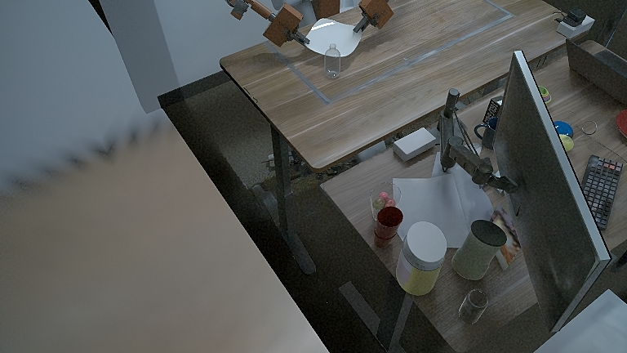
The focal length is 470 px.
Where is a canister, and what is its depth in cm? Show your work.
Pixel: (411, 268)
Opposite edges: (400, 253), (442, 264)
Size in pixels = √((442 − 400)² + (264 − 253)²) = 43 px
Real size ≈ 11.3 cm
Depth = focal length × real size / size in pixels = 470 × 11.3 / 43 = 123.5 cm
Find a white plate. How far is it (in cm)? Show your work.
Pixel: (346, 45)
Opposite edges: (309, 32), (357, 45)
Size in pixels = √((357 − 309)² + (45 − 32)²) = 50 px
Real size ≈ 21.6 cm
Depth = focal length × real size / size in pixels = 470 × 21.6 / 50 = 203.0 cm
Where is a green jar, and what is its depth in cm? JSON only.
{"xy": [484, 246], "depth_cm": 122.4}
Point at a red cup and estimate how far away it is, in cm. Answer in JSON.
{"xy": [384, 234], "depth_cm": 137.5}
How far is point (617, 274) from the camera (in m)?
2.270
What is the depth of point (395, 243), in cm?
145.0
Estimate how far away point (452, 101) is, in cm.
161.6
